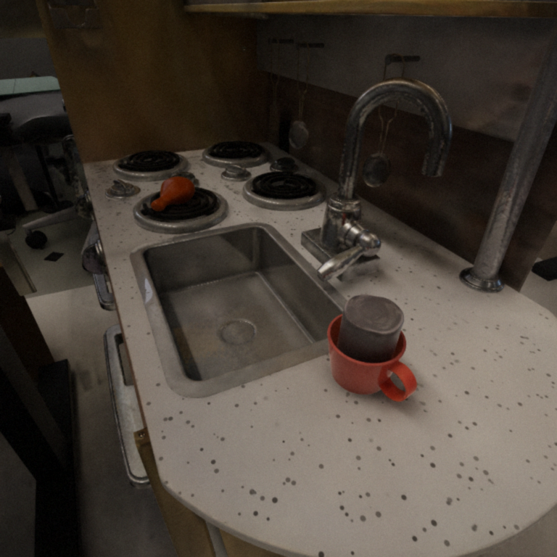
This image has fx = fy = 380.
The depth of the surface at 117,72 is 25.8 inches.
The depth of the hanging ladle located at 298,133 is 24.2 inches.
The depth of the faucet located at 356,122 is 14.0 inches.
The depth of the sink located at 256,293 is 19.8 inches.
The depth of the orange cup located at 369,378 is 10.6 inches.
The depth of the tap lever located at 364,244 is 15.2 inches.
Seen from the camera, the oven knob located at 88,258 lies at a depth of 20.7 inches.
